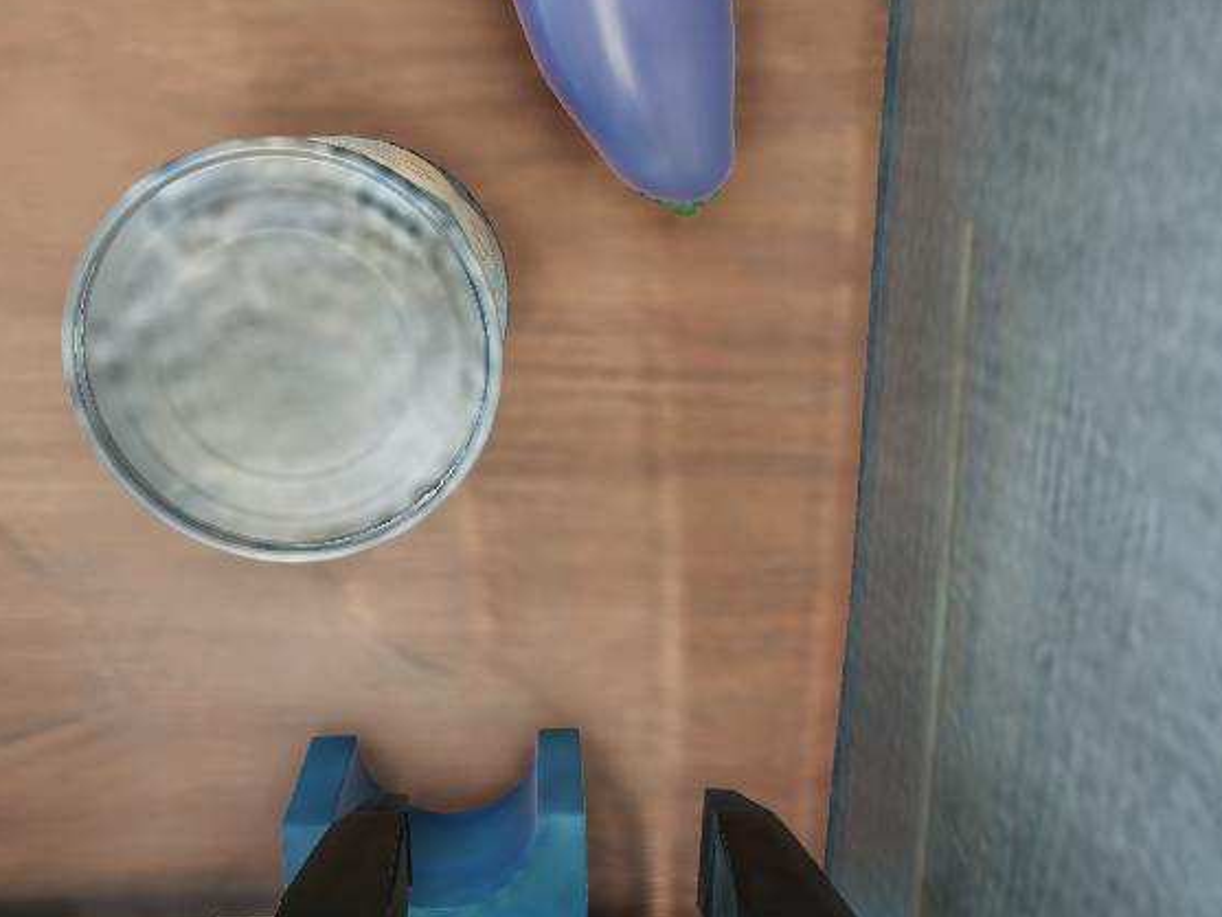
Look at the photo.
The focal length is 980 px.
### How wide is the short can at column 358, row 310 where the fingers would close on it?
6.6 cm

